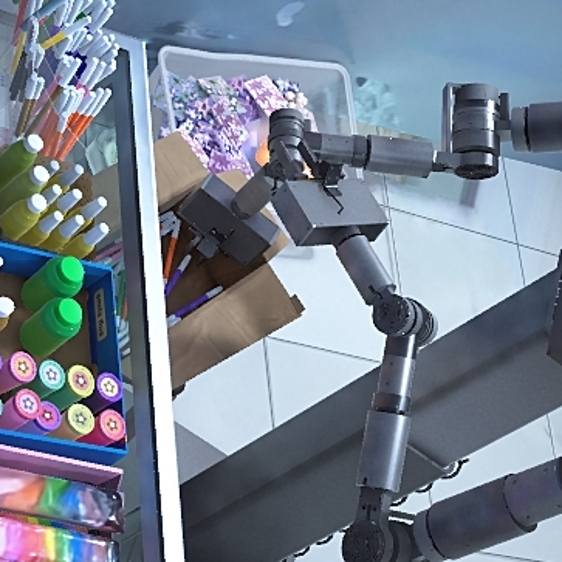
depth at pixel column 33, row 417	2.18m
pixel column 64, row 534 ↔ pixel column 231, row 188 distance	1.13m
closer to camera (pixel column 539, row 270 vs pixel column 237, row 424)	pixel column 237, row 424
camera range to pixel column 440, row 460	3.13m
